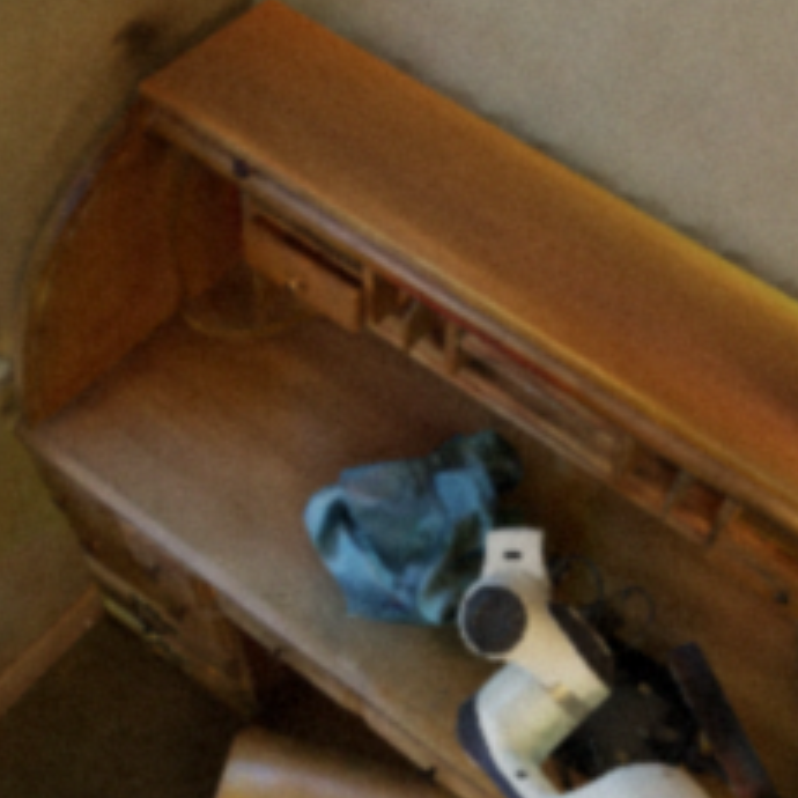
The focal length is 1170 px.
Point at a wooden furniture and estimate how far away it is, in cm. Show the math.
Position in the image: (53, 477)
Endpoints: (35, 470), (218, 611)
Apparent size = √((218 − 35)² + (611 − 470)²) = 231 px
Real size ≈ 35.2 cm
Distance from the camera = focal length × real size / apparent size = 1170 × 35.2 / 231 = 178.3 cm
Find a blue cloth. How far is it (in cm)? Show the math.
Position in the image: (421, 563)
Endpoints: (326, 568), (520, 507)
Apparent size = √((520 − 326)² + (568 − 507)²) = 203 px
Real size ≈ 26.6 cm
Distance from the camera = focal length × real size / apparent size = 1170 × 26.6 / 203 = 153.3 cm
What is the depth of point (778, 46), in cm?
122.7
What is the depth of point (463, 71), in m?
1.541
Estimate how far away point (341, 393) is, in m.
1.742
